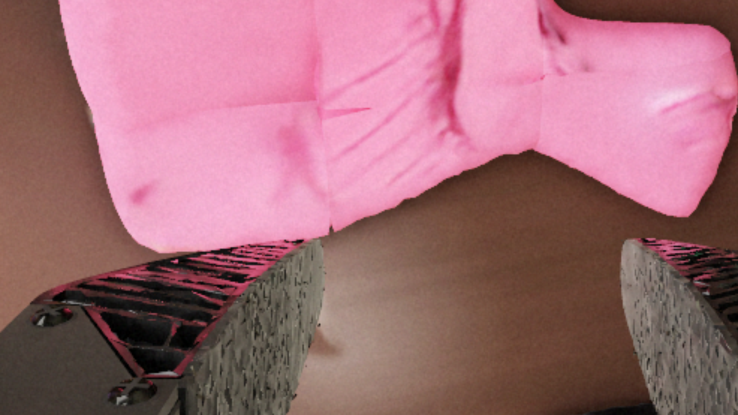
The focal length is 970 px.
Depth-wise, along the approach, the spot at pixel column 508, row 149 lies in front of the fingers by 26 cm.
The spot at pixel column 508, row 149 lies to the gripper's right.
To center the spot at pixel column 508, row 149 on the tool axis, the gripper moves 1 cm to the right and 4 cm down.
